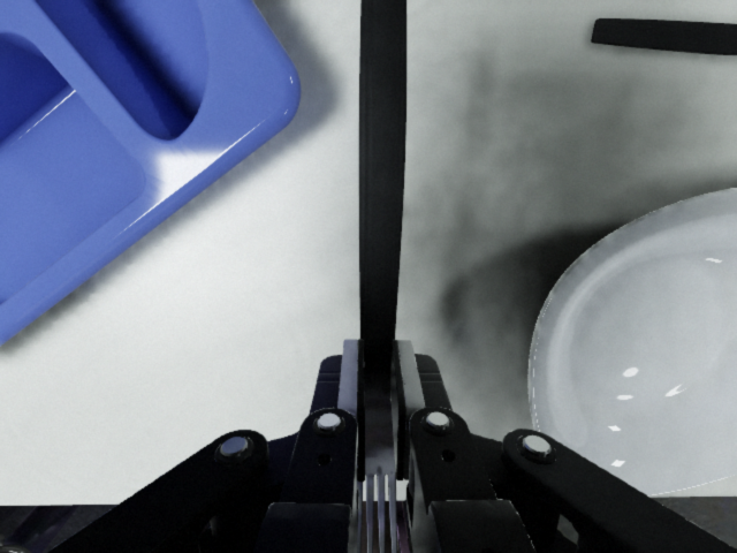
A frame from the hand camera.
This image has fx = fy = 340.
Work out how far the black handled fork at (385, 63) is from the camera's viewpoint. Answer in cm. No need to be exact.
8
How far back from the lens is the spot at pixel (732, 143)? Answer in cm. No need to be exact.
21
For this photo, is the spot at pixel (91, 467) or the spot at pixel (411, 528) closer to the camera?
spot at pixel (411, 528)
In the actual world, the black handled fork at (385, 63) is how far from the spot at pixel (347, 279)? Answer in cm. No need to be exact.
15
